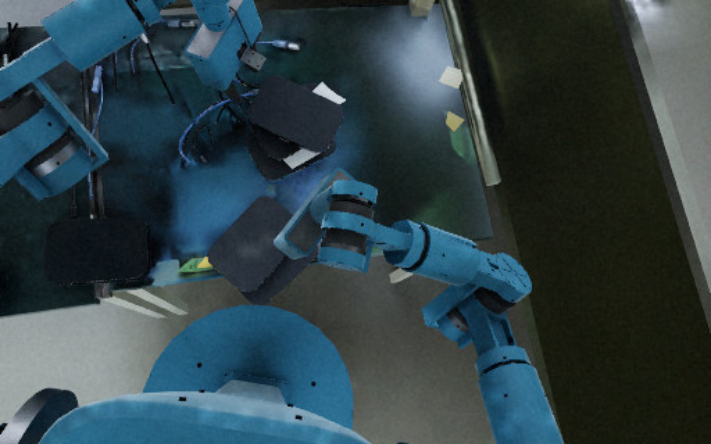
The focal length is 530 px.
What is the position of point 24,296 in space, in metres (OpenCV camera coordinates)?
(-0.577, 0.129, 0.919)

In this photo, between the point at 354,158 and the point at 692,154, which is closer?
the point at 354,158

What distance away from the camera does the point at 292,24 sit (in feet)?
3.719

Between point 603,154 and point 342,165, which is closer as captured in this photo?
point 342,165

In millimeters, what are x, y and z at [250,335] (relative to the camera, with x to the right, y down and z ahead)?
(-286, 308, 1438)

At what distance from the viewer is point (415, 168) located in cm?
110.0

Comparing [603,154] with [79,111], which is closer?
[79,111]

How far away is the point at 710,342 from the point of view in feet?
3.765

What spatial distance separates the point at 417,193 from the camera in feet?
3.565

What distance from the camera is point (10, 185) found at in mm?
960

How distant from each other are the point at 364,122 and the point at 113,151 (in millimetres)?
496

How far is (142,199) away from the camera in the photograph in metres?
0.993

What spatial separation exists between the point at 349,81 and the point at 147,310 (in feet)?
2.679

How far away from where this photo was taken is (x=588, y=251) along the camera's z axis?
1.152m

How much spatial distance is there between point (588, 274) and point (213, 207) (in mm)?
798

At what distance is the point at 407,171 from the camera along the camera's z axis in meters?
1.095

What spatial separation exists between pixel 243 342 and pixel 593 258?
2.962ft
